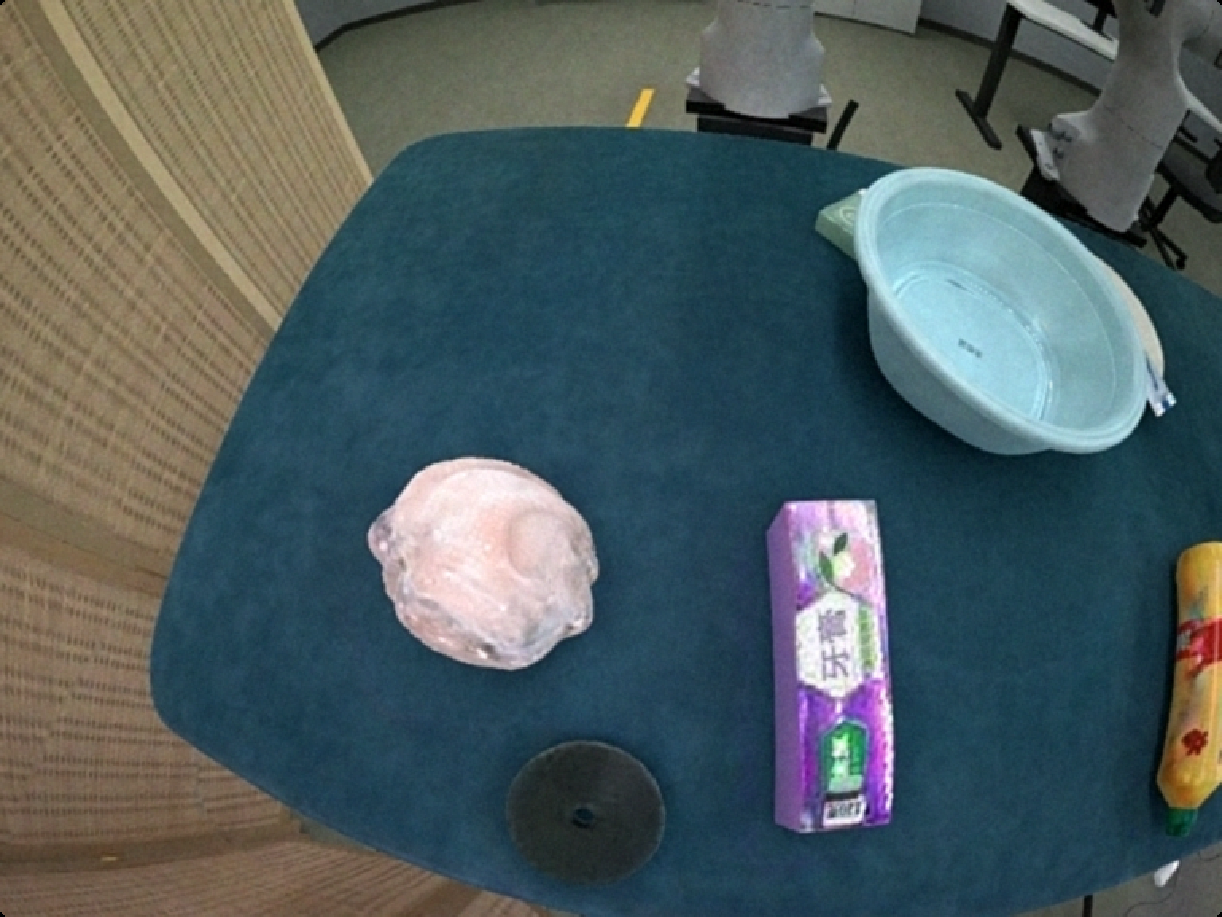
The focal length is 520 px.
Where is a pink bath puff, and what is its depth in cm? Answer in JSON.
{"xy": [452, 564], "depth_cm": 23.0}
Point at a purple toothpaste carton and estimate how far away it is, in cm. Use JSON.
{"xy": [832, 737], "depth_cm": 22.5}
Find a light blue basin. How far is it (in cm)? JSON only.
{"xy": [937, 325], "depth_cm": 36.3}
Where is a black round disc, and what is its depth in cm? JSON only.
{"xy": [556, 785], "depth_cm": 24.5}
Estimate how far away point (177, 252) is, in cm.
58.3
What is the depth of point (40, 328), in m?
0.353
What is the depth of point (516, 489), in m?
0.271
